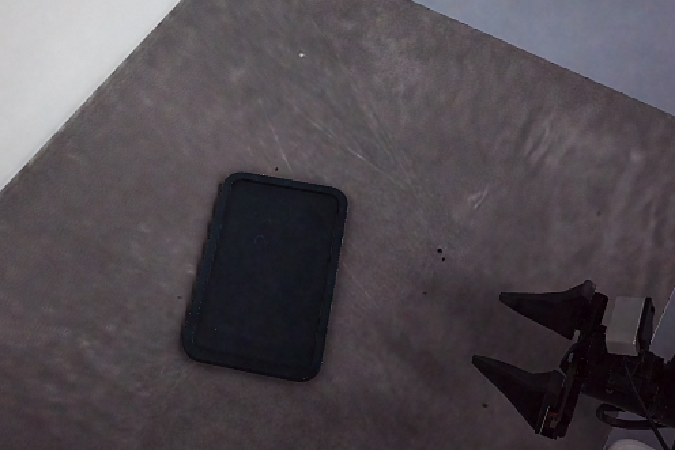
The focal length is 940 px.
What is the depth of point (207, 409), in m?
1.06
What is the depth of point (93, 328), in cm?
111.8
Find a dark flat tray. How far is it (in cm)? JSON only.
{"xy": [245, 318], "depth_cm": 111.5}
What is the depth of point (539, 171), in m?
1.23
